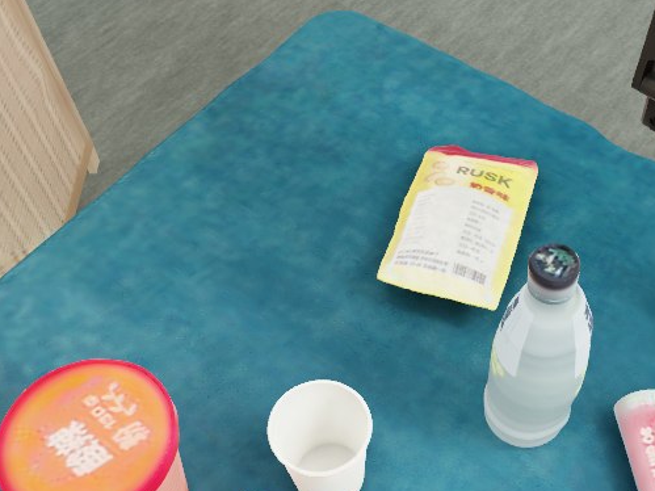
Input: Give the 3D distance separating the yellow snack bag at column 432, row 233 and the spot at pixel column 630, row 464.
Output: Around 24.0 cm.
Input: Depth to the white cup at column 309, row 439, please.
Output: 72.9 cm.
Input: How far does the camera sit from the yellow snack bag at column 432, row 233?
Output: It's about 79.9 cm away.
